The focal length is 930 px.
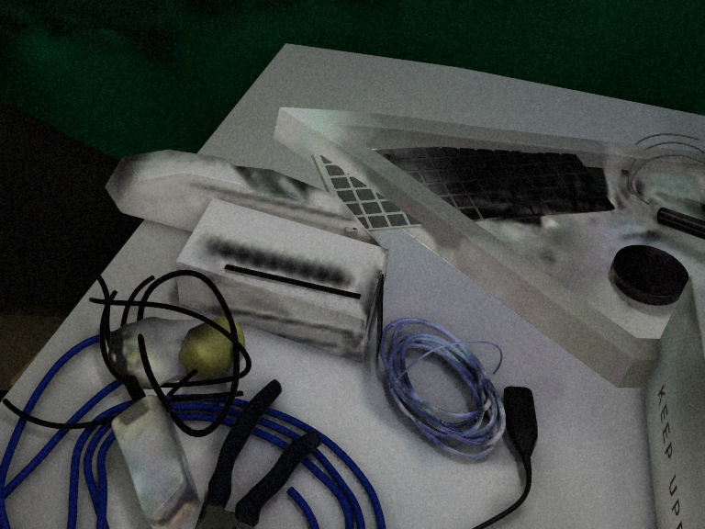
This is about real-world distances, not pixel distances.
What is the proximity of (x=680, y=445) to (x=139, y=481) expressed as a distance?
39.0 centimetres

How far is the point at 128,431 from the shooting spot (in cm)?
66.8

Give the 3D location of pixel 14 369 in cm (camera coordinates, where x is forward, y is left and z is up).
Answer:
(170.1, 61.6, -19.1)

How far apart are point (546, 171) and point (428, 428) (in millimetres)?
356

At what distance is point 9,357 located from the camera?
5.650ft

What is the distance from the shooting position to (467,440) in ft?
2.383

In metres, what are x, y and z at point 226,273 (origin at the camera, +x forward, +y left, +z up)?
(0.796, 0.108, -0.007)

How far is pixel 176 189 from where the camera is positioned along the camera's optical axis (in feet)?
2.904

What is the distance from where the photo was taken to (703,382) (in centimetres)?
66.3

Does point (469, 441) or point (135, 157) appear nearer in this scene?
point (469, 441)

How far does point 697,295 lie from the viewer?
724mm

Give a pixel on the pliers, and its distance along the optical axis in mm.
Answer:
(273, 482), 672 mm

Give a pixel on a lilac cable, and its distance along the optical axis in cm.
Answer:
(446, 430), 73.1 cm

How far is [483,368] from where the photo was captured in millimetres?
784

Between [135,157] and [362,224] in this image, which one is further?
[135,157]

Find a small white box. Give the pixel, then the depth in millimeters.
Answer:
(269, 267), 805 millimeters

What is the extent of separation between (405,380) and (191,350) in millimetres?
176

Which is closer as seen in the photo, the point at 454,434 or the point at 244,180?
the point at 454,434

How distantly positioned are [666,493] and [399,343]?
0.248 m

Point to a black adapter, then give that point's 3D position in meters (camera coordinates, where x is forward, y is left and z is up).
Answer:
[523, 413], at (0.753, -0.138, -0.120)

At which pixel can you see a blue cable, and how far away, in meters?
(100, 511), 0.647 meters

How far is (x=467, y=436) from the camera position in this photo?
0.733m
